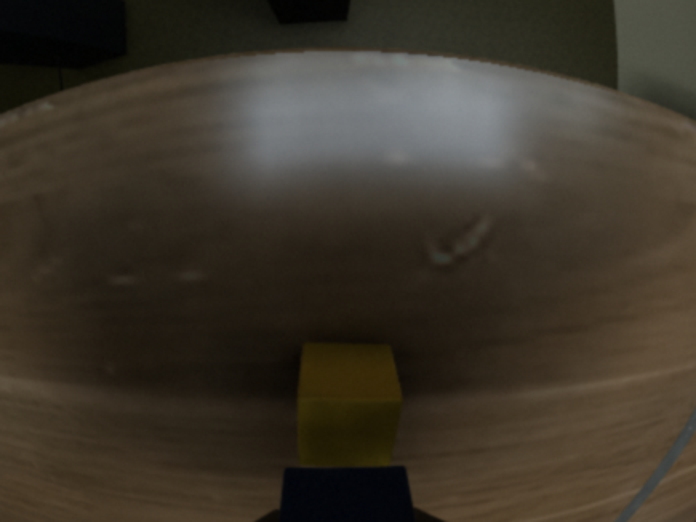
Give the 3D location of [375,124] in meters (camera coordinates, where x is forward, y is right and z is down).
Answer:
(0.093, 0.007, -0.035)

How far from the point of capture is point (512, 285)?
111mm

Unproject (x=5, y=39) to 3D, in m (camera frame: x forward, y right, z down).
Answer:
(0.339, -0.508, -0.364)

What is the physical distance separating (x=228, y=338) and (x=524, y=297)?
0.095 m

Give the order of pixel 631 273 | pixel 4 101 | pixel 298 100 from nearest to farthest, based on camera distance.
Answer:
pixel 298 100
pixel 631 273
pixel 4 101

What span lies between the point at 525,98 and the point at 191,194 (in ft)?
0.314

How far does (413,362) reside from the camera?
0.119 metres

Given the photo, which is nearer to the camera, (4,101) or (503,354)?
(503,354)

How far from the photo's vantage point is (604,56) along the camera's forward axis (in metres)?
0.724

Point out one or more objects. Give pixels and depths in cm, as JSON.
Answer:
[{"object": "yellow block", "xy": [344, 423], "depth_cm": 9.2}]

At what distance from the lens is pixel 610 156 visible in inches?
3.80

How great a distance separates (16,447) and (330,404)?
0.197 metres

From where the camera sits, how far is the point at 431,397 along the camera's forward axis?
125 millimetres

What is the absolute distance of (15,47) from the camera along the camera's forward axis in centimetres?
38.5

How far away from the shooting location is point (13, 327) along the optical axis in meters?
0.108

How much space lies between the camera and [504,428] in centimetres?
13.4

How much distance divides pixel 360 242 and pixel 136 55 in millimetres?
895
